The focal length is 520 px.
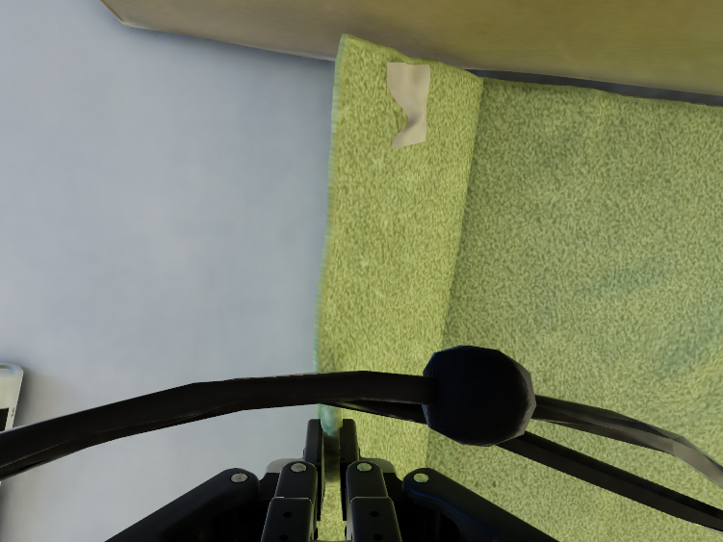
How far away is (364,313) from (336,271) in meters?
0.028

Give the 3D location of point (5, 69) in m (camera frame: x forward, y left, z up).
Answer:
(0.246, 0.177, 0.100)

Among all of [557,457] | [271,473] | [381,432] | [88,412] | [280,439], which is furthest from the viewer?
[280,439]

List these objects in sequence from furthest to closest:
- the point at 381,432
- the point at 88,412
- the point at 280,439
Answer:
1. the point at 280,439
2. the point at 381,432
3. the point at 88,412

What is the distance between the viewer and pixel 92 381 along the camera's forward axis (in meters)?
0.273

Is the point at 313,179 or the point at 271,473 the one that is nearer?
the point at 271,473

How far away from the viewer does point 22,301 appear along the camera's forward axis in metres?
0.264

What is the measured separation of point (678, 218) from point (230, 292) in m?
0.237

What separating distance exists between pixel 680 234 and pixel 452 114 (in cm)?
13.8

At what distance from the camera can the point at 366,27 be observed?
0.691 ft

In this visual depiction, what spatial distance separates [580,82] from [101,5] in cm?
24.1

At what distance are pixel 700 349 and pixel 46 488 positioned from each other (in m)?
0.368

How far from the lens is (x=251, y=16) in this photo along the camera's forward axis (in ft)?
0.693

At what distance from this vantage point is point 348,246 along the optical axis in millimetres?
216

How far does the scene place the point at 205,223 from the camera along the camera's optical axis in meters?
0.265

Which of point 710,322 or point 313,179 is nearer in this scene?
point 313,179

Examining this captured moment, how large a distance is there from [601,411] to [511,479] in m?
0.209

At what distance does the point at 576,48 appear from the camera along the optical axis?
225mm

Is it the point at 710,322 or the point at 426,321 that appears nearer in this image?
the point at 426,321

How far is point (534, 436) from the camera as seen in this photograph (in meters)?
0.118

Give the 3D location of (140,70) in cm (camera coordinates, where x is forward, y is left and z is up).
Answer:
(25.1, 11.1, 10.0)

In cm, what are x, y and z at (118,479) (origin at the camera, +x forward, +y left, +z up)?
(28.2, 13.7, -11.8)

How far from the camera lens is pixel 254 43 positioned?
0.247 m
